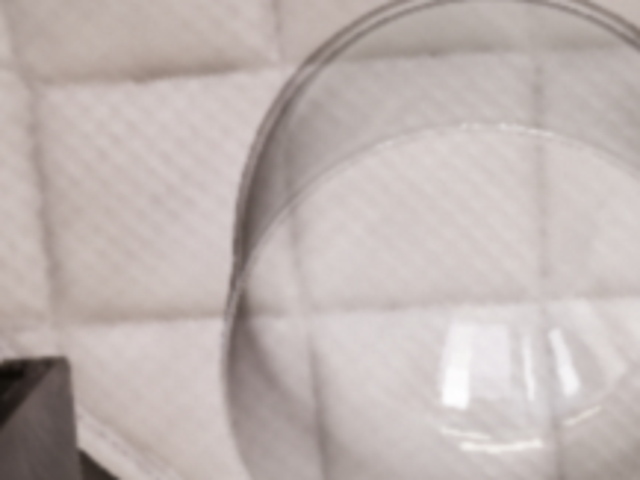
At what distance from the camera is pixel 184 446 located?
29.4 cm

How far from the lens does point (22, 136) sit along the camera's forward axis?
0.283m

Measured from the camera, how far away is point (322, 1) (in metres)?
0.266

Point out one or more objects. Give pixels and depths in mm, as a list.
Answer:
- clear stemless glass (470, 178): 264 mm

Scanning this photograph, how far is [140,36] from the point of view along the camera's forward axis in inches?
10.74

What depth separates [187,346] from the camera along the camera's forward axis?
0.289 m

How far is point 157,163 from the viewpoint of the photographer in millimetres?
279

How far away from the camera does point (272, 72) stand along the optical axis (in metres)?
0.274

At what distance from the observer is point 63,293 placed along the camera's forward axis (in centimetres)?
29.1
